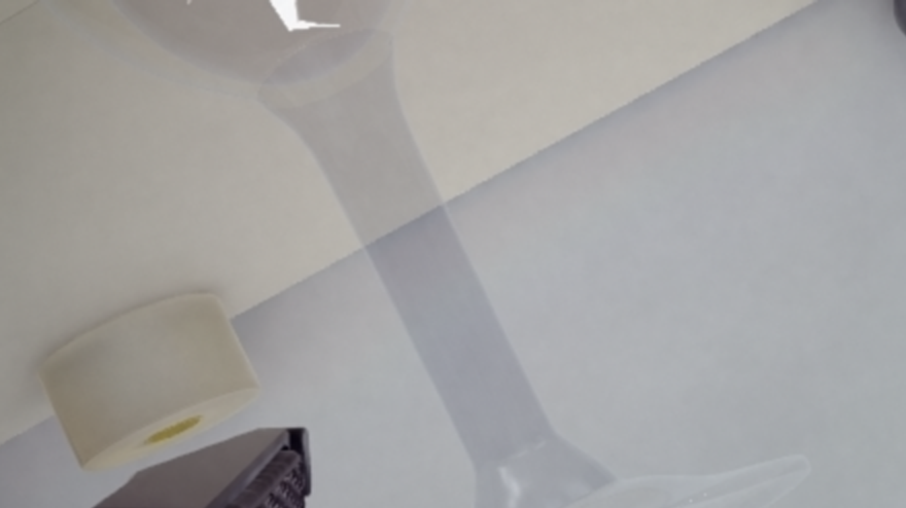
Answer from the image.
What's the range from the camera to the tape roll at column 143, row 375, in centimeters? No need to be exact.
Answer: Maybe 62cm.
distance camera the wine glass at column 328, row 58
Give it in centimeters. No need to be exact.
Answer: Roughly 18cm.
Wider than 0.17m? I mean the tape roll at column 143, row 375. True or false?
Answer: False.
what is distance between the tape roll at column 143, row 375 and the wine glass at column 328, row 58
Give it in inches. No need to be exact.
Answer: I'd say 19in.
